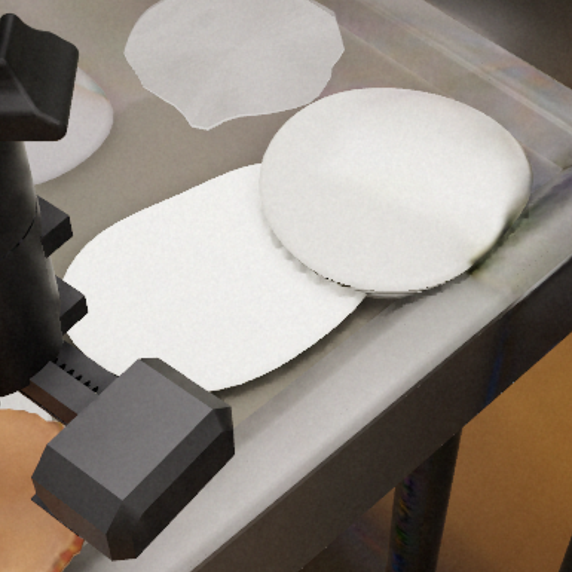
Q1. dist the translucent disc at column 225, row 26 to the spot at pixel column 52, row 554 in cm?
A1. 40.4

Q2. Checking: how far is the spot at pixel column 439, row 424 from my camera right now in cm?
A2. 65.7

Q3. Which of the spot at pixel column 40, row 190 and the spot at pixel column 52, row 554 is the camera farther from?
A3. spot at pixel column 40, row 190

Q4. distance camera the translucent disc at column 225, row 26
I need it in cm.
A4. 77.4

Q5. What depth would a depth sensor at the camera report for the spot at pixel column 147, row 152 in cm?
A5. 70.7

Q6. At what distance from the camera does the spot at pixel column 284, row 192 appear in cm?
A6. 65.4

